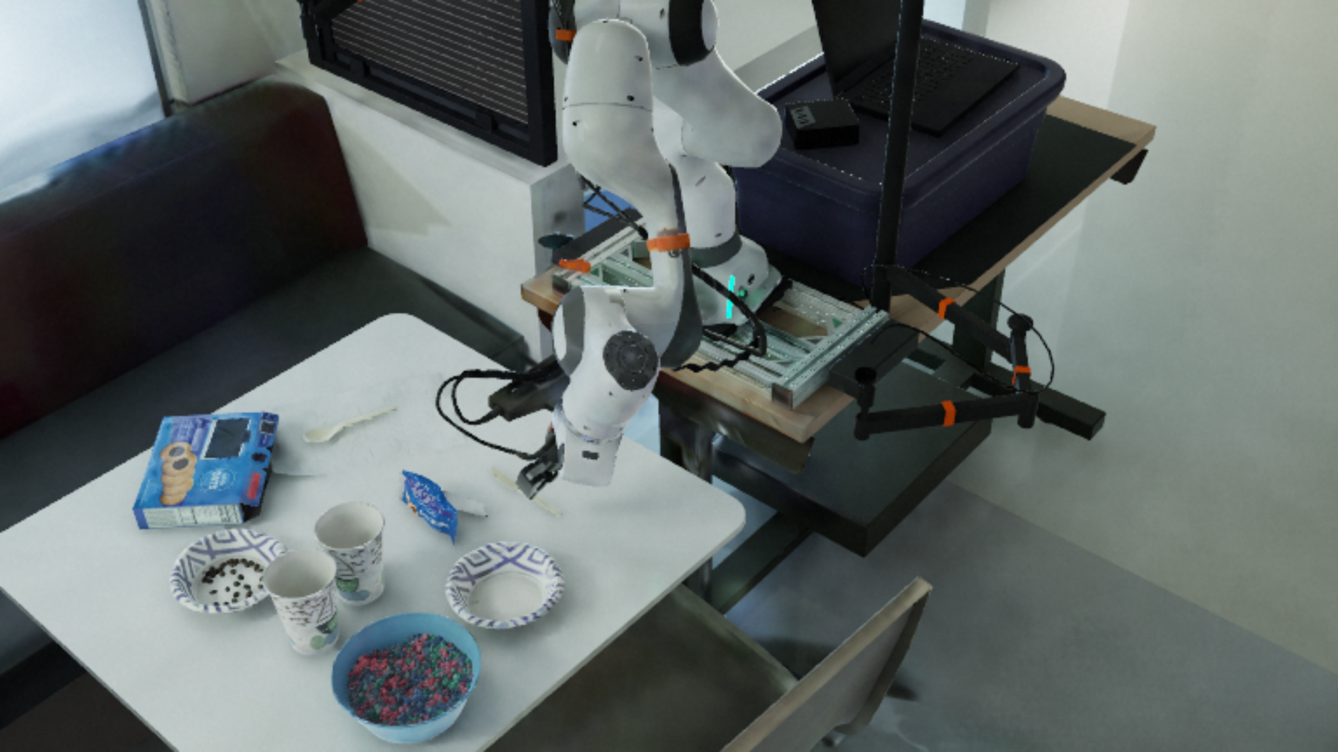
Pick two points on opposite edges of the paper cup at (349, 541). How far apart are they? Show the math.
Real size ~ 13.3 cm
Opposite edges: (349, 501), (349, 604)
Apparent size = 604 - 501 = 103 px
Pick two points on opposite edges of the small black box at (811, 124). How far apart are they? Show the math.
Real size ~ 12.3 cm
Opposite edges: (786, 127), (858, 120)
Apparent size = sqrt((858 - 786)**2 + (127 - 120)**2) = 72 px
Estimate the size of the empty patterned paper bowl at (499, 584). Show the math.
Real size ~ 15.1 cm
Opposite edges: (446, 584), (564, 584)
Apparent size = 564 - 446 = 118 px
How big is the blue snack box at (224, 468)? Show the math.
Real size ~ 17.1 cm
Opposite edges: (144, 473), (271, 466)
Apparent size = sqrt((271 - 144)**2 + (473 - 466)**2) = 127 px
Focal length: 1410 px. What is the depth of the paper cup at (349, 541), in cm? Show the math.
Distance from the camera = focal length * real size / apparent size = 1410 * 13.3 / 103 = 182.1 cm
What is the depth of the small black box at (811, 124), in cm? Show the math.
Distance from the camera = focal length * real size / apparent size = 1410 * 12.3 / 72 = 240.9 cm
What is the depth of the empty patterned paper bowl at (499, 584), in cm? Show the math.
Distance from the camera = focal length * real size / apparent size = 1410 * 15.1 / 118 = 180.4 cm
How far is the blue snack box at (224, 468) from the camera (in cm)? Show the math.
Distance from the camera = focal length * real size / apparent size = 1410 * 17.1 / 127 = 189.9 cm
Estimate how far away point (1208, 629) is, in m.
2.789
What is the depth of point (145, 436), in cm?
248.5
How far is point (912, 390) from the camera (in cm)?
313.5
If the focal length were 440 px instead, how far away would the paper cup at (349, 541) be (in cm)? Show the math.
Distance from the camera = focal length * real size / apparent size = 440 * 13.3 / 103 = 56.8 cm
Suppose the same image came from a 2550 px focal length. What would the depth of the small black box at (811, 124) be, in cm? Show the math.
Distance from the camera = focal length * real size / apparent size = 2550 * 12.3 / 72 = 435.6 cm
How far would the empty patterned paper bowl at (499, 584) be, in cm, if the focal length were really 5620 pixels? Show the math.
Distance from the camera = focal length * real size / apparent size = 5620 * 15.1 / 118 = 719.2 cm
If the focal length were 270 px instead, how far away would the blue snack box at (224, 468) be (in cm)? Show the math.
Distance from the camera = focal length * real size / apparent size = 270 * 17.1 / 127 = 36.4 cm
